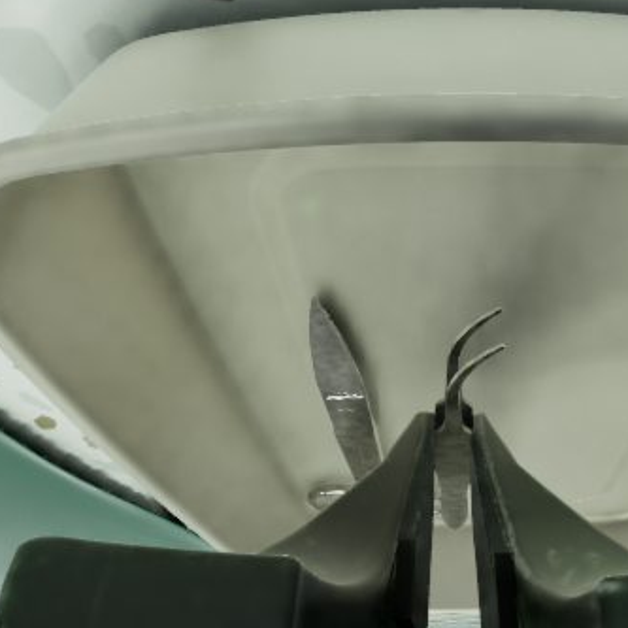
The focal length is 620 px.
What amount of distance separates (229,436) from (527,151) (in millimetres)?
114

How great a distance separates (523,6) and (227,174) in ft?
0.190

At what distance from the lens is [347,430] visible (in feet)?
0.567

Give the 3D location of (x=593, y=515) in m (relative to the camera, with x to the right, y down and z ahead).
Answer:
(0.116, 0.087, 0.236)

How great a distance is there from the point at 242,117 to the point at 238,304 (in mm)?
91

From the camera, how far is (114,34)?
0.090 metres

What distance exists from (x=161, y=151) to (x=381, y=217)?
62mm

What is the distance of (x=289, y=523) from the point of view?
0.749 feet

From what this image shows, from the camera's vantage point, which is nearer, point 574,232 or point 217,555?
point 217,555

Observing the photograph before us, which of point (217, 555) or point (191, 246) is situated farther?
point (191, 246)

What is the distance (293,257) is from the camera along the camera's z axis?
124 millimetres

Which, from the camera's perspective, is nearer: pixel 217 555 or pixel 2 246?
pixel 217 555

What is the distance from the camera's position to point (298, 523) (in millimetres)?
240

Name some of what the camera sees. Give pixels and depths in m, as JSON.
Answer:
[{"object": "silver tweezers", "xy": [449, 451], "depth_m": 0.125}, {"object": "silver scissors", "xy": [357, 440], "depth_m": 0.177}]

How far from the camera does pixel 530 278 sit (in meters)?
0.119

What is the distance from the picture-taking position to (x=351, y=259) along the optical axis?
12.2 centimetres

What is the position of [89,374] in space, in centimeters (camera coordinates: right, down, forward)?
(-4.1, 1.0, 10.9)

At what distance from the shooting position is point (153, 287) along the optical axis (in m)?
0.129
